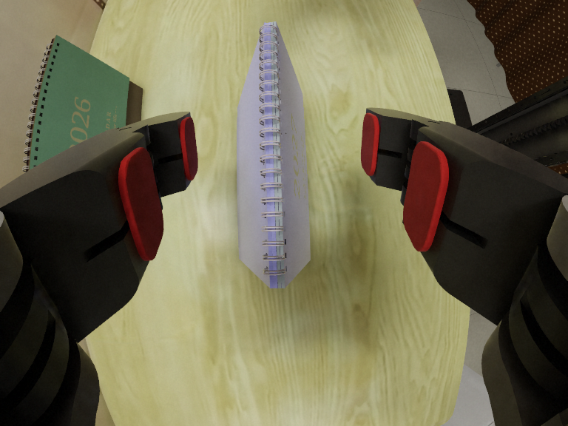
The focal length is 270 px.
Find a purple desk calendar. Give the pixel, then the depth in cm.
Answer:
[283, 197], 16.4 cm

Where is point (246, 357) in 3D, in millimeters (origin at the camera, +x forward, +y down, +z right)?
(311, 189, -49)

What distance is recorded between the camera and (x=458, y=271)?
2.51 inches

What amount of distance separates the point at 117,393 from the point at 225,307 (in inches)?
10.16

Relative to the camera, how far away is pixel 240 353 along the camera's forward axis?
1.020 feet

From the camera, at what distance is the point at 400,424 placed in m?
0.311

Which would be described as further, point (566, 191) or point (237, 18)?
point (237, 18)

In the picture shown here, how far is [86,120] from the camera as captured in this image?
219mm

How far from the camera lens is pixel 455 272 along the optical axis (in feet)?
0.212

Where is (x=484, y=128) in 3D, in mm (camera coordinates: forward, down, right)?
(482, -200, 474)

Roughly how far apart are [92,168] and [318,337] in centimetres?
32.7

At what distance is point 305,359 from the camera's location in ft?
1.028

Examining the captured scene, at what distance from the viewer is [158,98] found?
0.324m

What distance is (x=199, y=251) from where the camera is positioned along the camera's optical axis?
0.316 meters

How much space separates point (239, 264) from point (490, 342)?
11.50 inches

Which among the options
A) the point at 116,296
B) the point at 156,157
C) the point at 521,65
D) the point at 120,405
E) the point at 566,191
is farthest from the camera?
the point at 521,65

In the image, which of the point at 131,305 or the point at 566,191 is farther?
the point at 131,305

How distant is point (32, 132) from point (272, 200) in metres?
0.226
